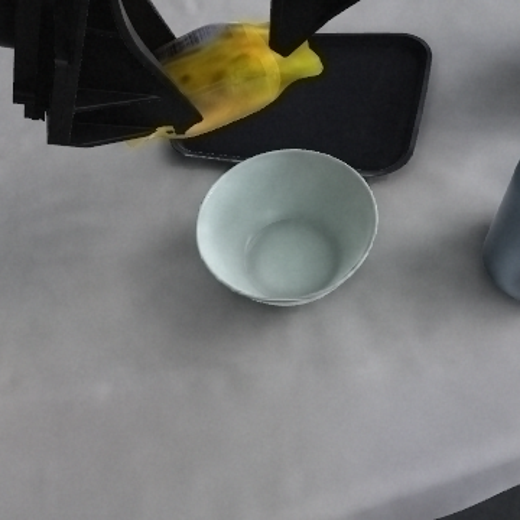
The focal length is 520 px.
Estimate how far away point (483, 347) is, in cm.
31.8
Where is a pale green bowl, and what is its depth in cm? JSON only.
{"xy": [298, 215], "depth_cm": 39.0}
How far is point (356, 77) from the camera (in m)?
0.455
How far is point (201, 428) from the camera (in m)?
0.342
